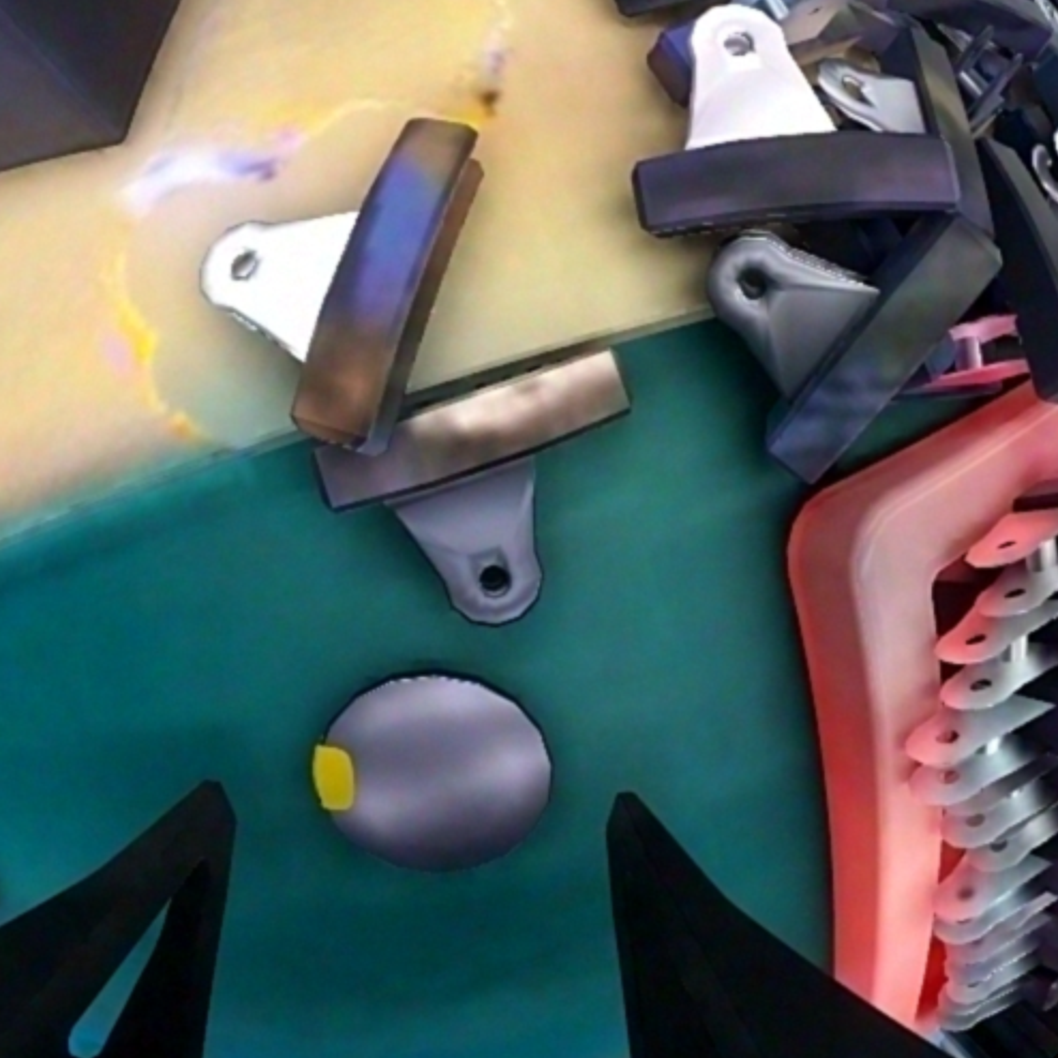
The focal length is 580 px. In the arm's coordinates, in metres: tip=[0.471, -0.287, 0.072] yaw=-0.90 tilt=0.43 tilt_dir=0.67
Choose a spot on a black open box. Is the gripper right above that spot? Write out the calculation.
Black open box: at (58, 93)
Going straight down, the gripper lands at: (421, 775)
Offset right in the image ≈ -0.077 m
Offset up in the image ≈ 0.143 m
Image right, in the arm's axes = (cos(yaw), sin(yaw)) = (cos(-0.90), sin(-0.90)) = (0.622, -0.783)
Image up, in the arm's axes = (-sin(yaw), cos(yaw)) = (0.783, 0.622)
Move = offset right · image right + offset up · image up = -0.077 · (0.622, -0.783) + 0.143 · (0.783, 0.622) = (0.064, 0.149) m
New position = tip + move = (0.471, -0.287) + (0.064, 0.149) = (0.535, -0.138) m
Length of the move = √(0.064² + 0.149²) = 0.162 m
Lined up (within 0.02 m)? 0.162 ≥ 0.02, so no
